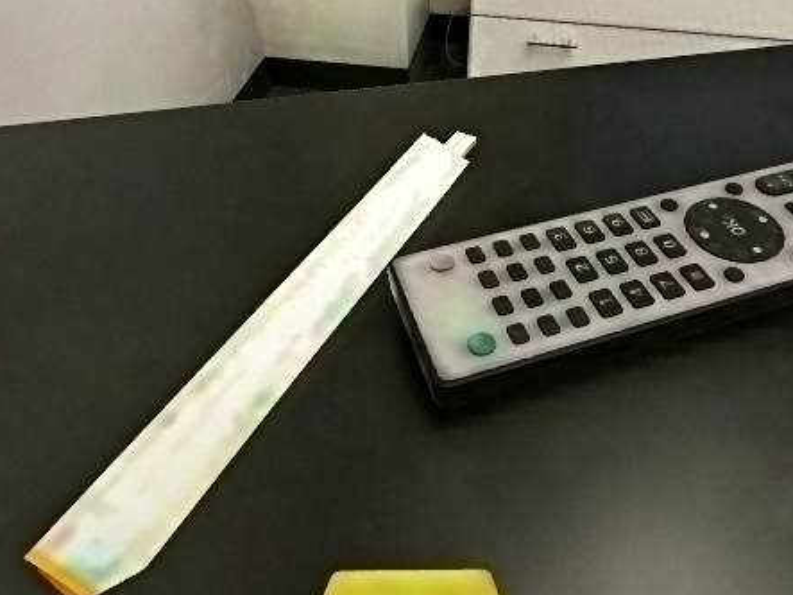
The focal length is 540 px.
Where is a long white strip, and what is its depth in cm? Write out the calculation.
Pixel: (278, 336)
Edge pixels: (59, 589), (475, 144)
Size in pixels = sqrt((475 - 59)^2 + (589 - 144)^2) = 609 px
Physical size: about 19.4 cm
Distance from the camera = focal length * physical size / size in pixels = 540 * 19.4 / 609 = 17.2 cm
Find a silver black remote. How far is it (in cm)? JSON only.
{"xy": [493, 289], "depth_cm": 15.1}
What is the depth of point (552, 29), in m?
1.375
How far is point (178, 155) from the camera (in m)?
0.225
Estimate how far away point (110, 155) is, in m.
0.225
